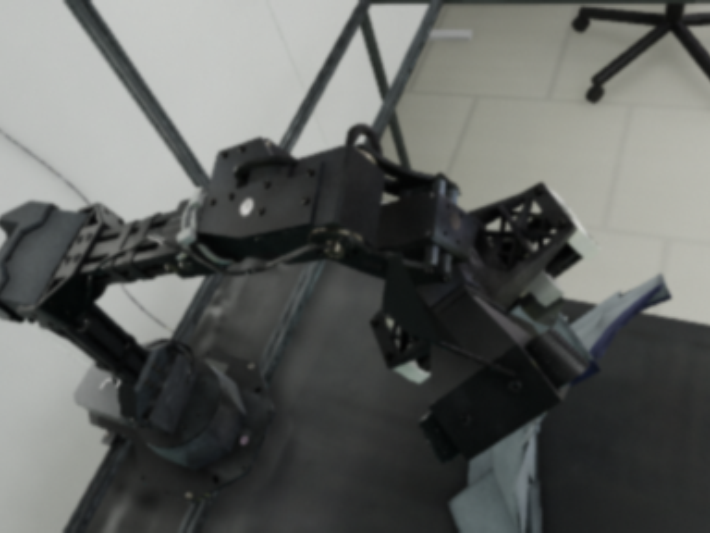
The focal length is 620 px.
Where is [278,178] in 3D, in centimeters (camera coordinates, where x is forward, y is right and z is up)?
(33.0, -4.1, 4.7)

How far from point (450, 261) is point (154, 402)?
1.751 ft

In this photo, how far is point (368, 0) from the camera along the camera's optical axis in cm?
137.6

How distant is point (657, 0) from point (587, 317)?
764mm

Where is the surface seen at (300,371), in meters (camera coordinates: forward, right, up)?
(0.923, -0.081, -0.156)

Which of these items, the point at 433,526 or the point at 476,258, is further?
the point at 433,526

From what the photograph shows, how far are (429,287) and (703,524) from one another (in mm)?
548

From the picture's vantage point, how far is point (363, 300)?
0.962 metres

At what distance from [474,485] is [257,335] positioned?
410 millimetres

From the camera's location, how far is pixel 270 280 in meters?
1.033

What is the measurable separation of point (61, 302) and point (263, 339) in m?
0.527

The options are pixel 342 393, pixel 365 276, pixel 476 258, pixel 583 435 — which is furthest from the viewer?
pixel 365 276

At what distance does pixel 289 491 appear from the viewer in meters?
0.827

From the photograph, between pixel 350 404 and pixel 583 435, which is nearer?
pixel 583 435

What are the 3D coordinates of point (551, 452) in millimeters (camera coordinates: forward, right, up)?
(769, 243, -229)

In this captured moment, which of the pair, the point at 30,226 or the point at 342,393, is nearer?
the point at 30,226

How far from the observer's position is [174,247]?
36.7cm

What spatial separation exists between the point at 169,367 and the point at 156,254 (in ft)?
1.367

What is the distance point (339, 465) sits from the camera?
0.829m

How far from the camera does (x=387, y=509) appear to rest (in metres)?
0.782

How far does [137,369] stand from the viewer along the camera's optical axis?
2.319 feet

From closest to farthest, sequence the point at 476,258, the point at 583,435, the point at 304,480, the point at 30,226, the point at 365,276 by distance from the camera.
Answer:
the point at 476,258, the point at 30,226, the point at 583,435, the point at 304,480, the point at 365,276

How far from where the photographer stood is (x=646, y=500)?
71.4cm
